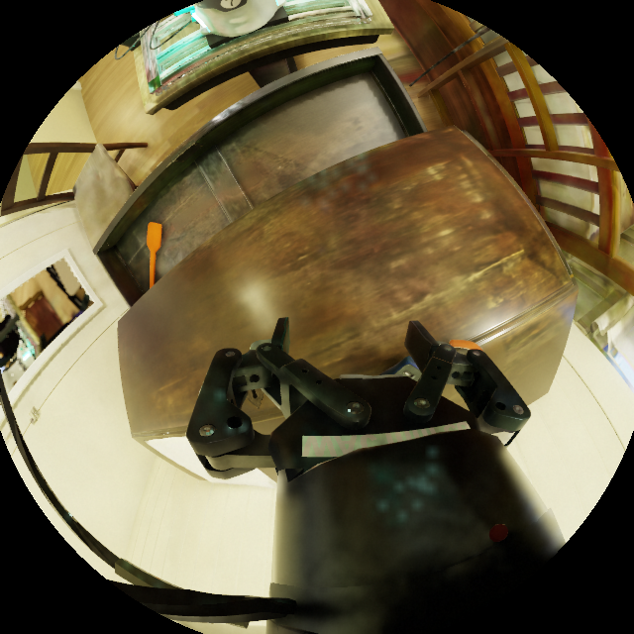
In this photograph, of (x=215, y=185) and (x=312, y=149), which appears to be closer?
(x=312, y=149)

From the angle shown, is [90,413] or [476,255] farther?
[90,413]

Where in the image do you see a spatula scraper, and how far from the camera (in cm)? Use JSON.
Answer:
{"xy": [152, 228], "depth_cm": 49.7}

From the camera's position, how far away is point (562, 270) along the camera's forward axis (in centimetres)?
18.4

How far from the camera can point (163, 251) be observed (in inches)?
21.37

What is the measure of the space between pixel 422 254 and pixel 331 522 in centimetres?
29.0

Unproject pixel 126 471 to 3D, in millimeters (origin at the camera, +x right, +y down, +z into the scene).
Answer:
(-828, 669, 601)

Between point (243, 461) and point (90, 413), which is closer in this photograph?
point (243, 461)

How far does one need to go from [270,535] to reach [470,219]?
73.6cm

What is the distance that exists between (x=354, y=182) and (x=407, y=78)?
1.15 metres

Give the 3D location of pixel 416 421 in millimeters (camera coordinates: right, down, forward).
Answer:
(36, 37, 72)

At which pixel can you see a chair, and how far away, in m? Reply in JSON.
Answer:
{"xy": [109, 180], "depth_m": 0.575}

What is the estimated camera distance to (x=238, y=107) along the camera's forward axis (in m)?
0.30

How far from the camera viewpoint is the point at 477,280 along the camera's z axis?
23.3 cm

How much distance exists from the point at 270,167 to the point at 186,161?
8.15 inches

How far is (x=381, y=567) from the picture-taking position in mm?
19

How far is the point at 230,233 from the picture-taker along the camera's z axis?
1.255 ft

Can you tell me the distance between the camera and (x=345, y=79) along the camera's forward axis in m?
0.32

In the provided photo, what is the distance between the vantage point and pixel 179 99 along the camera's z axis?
0.32m
